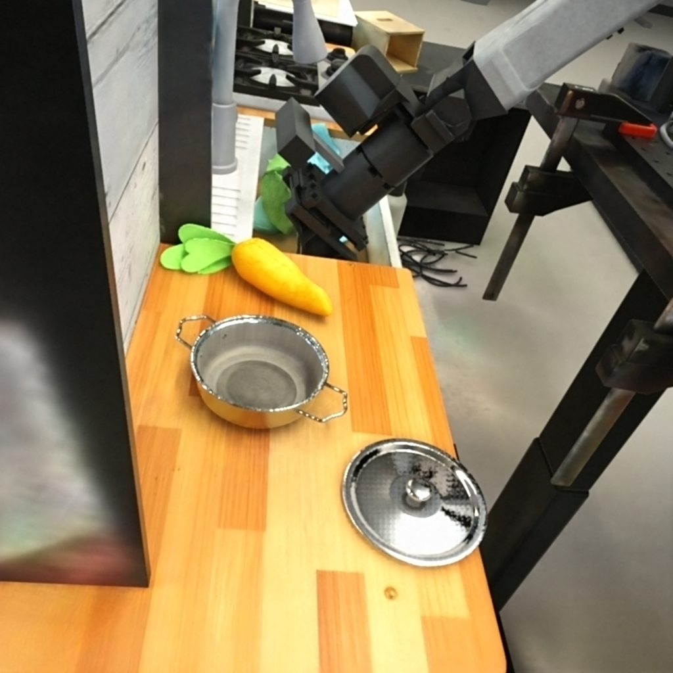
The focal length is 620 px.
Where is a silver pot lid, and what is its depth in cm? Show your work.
Location: (404, 516)
Endpoints: (351, 460), (478, 544)
Apparent size = sqrt((478 - 351)^2 + (544 - 460)^2) = 152 px
True size: about 9.8 cm
Depth = focal length * true size / apparent size = 620 * 9.8 / 152 = 40.0 cm
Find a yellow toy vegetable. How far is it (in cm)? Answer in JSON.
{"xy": [264, 257], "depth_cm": 53.6}
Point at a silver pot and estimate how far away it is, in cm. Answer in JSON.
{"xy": [233, 383], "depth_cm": 46.3}
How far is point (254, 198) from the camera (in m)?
0.678
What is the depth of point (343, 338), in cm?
52.9
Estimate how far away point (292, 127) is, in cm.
57.3
